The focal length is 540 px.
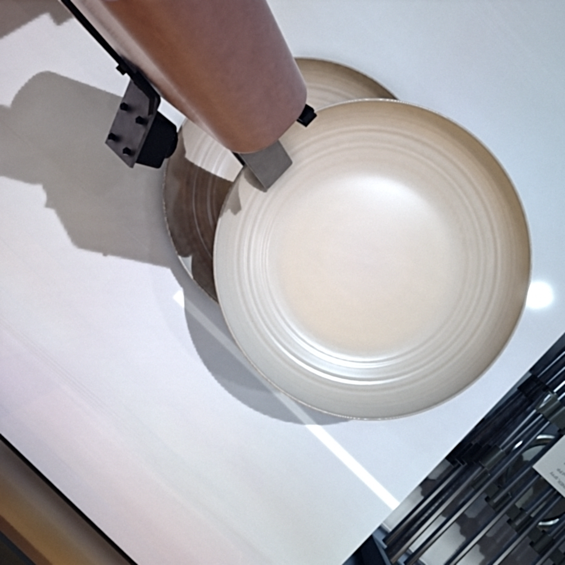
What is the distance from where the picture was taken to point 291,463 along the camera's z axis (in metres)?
0.408

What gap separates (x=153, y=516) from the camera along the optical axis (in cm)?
40.4

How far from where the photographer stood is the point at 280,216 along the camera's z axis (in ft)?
1.127

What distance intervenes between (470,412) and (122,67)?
339 mm

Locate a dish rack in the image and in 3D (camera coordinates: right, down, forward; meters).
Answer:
(535, 396), at (0.222, 0.100, 0.476)

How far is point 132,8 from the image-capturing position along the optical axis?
0.161m

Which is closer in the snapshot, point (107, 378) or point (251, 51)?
point (251, 51)

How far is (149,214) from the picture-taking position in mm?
403

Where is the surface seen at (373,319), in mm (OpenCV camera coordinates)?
(58, 24, 349)

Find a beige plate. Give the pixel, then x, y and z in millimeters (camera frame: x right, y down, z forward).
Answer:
(417, 274), at (87, -5, 350)

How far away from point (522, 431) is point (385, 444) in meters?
0.184

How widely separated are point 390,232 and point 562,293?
0.164m

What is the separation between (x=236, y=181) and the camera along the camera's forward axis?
317mm

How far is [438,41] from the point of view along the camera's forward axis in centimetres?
41.1

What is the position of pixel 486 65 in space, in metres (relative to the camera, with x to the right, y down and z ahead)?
(0.155, -0.165, 0.412)

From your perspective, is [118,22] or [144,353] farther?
[144,353]

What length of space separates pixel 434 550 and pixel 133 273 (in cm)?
49.7

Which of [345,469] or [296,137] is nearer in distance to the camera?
[296,137]

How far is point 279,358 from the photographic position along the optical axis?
0.339 meters
